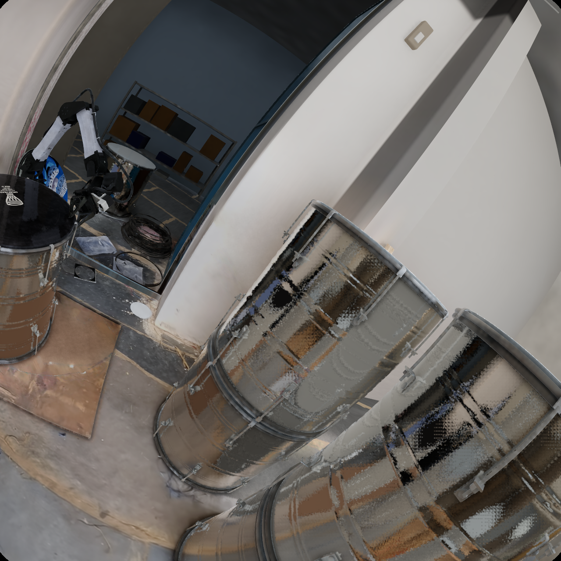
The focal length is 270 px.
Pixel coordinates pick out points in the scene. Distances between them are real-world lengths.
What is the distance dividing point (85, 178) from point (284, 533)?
107.67 inches

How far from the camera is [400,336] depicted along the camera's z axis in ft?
1.573

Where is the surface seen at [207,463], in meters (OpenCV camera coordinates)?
(-0.208, 0.526, 0.629)

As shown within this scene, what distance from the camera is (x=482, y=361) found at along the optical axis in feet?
0.698

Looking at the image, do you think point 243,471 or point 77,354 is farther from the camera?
point 77,354

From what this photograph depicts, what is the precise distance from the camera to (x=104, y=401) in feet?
2.360

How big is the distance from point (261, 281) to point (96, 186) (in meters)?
0.659

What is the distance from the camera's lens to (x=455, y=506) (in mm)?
151

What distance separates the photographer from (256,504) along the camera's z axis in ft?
1.293

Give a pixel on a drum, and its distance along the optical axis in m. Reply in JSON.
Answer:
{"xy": [295, 327], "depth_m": 0.509}

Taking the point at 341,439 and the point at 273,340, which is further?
the point at 273,340

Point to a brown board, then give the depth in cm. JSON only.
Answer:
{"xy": [44, 377], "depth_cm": 59.2}

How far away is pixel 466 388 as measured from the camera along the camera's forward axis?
213 mm

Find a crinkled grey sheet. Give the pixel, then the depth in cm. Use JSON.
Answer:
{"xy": [87, 246], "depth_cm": 125.4}

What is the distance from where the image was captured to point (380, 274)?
17.58 inches

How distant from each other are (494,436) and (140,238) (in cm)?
196.7

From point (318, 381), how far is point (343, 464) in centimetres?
21.9

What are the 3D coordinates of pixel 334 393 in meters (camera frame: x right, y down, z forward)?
(0.112, 0.235, 0.521)

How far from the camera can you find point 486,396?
18.7 centimetres

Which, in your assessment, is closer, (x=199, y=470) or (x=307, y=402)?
(x=307, y=402)
